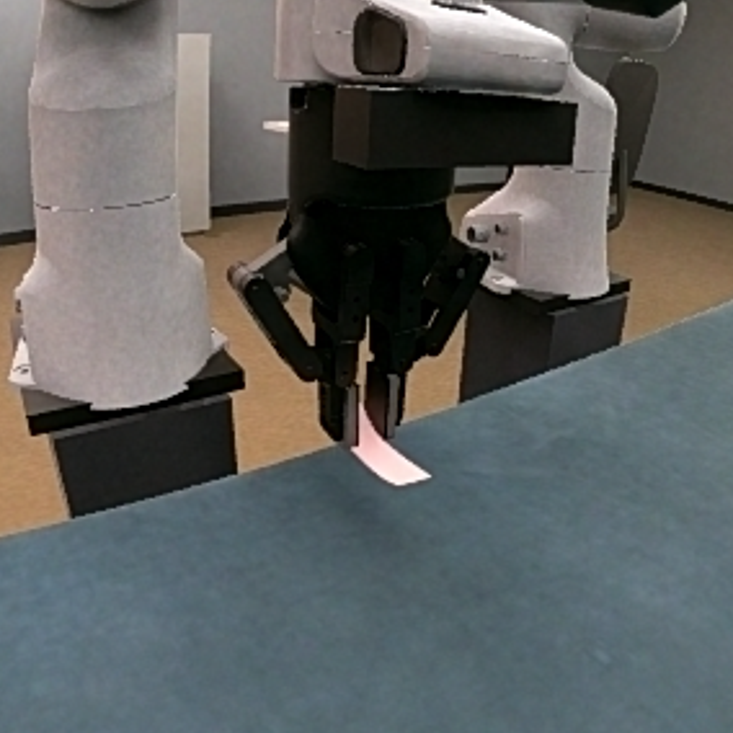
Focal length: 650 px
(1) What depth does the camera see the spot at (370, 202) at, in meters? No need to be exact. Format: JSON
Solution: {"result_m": 0.25}
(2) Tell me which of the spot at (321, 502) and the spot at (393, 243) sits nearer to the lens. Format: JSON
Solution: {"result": "spot at (393, 243)"}
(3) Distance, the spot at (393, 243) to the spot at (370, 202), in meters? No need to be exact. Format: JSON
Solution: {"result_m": 0.04}
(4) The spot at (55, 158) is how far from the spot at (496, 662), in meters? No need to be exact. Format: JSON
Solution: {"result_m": 0.39}
